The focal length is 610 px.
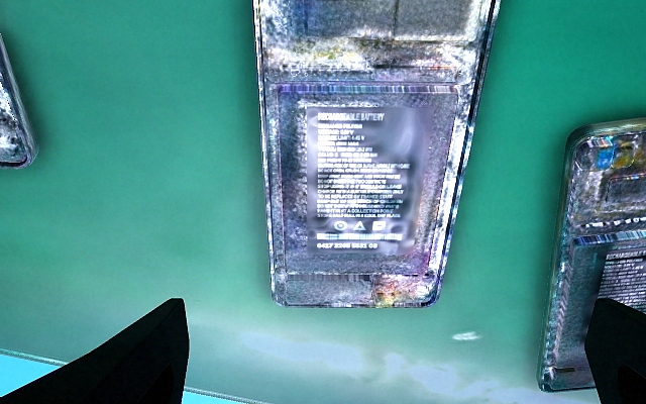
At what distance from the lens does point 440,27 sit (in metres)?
0.19

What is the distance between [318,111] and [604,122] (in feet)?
0.34

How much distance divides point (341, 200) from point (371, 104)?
0.04 metres

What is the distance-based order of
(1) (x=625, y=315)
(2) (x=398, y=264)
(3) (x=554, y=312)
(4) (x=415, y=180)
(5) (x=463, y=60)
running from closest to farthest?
(1) (x=625, y=315)
(5) (x=463, y=60)
(4) (x=415, y=180)
(2) (x=398, y=264)
(3) (x=554, y=312)

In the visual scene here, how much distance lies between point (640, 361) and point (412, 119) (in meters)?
0.12

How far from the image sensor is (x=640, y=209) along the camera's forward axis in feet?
0.78

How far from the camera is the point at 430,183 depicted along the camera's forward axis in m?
0.23

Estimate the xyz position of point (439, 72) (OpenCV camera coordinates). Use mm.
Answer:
(38, -42, 197)

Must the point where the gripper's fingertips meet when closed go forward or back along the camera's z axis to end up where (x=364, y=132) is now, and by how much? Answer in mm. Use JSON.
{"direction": "forward", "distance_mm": 77}

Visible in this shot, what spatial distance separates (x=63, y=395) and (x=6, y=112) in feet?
0.52

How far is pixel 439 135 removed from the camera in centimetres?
21.2

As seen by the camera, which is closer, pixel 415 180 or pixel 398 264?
pixel 415 180

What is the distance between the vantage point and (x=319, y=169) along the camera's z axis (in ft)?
0.72

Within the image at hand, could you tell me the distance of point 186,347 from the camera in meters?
0.13

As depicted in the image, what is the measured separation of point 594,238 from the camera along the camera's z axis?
0.25 meters

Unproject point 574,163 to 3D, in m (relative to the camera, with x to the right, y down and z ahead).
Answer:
(0.091, -0.014, 0.220)

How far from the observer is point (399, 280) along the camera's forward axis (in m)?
0.26

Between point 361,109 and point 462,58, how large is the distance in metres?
0.04

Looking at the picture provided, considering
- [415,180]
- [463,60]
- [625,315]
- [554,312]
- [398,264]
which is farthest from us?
[554,312]

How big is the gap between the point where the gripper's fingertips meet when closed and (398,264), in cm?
12.1

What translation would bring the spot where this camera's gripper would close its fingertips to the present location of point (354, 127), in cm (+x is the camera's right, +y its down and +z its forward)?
(-0.3, -5.2, 7.6)

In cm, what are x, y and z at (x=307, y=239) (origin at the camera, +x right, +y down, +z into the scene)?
(-0.6, 1.5, 24.4)

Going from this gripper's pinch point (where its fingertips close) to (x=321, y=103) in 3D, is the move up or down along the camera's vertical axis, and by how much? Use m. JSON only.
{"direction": "up", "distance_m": 0.059}

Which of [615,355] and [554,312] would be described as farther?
[554,312]

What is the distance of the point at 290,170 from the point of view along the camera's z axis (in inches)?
8.71

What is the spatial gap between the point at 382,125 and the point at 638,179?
100 millimetres

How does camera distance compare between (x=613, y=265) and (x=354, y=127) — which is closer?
(x=354, y=127)
